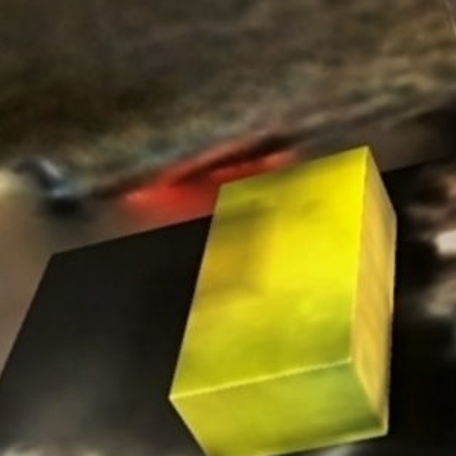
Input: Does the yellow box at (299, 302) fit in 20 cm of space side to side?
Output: yes
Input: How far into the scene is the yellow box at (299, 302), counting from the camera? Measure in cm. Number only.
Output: 53.3
